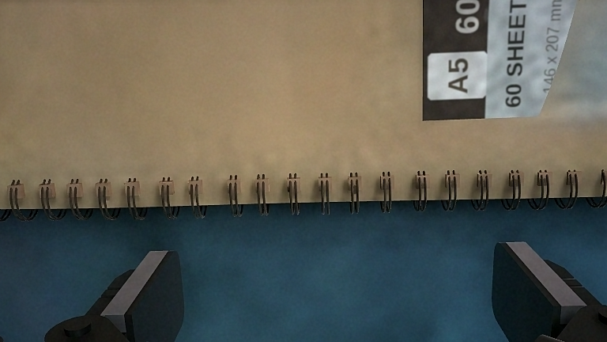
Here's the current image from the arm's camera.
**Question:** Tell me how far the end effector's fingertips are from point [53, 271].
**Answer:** 87 millimetres.

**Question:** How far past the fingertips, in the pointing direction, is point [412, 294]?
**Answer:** 10 millimetres.

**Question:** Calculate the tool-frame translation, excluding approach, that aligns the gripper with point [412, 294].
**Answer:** Right by 24 millimetres / down by 13 millimetres.

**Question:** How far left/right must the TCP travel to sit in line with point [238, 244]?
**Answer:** Left by 29 millimetres.

